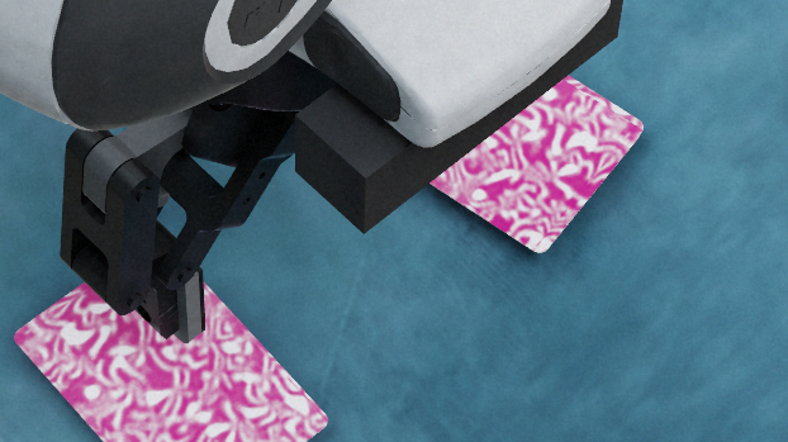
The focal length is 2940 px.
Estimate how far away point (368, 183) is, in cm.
70.6
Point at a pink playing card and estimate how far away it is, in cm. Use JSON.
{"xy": [207, 412], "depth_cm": 89.7}
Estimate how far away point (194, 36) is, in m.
0.59
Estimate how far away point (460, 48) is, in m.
0.70
